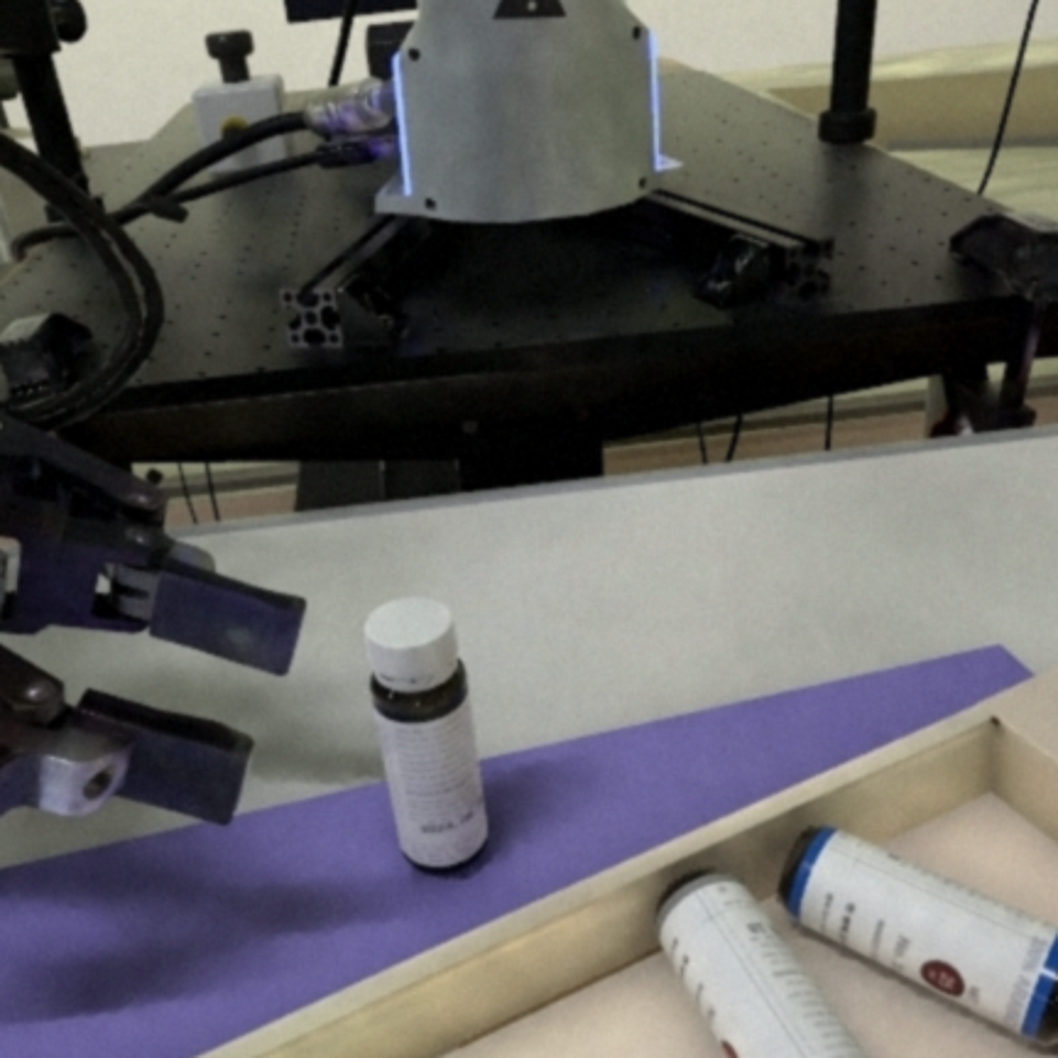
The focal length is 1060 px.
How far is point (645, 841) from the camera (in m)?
0.291
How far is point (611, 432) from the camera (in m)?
0.611
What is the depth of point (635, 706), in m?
0.340
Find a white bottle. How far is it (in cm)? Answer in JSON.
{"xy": [873, 909], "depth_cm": 23.8}
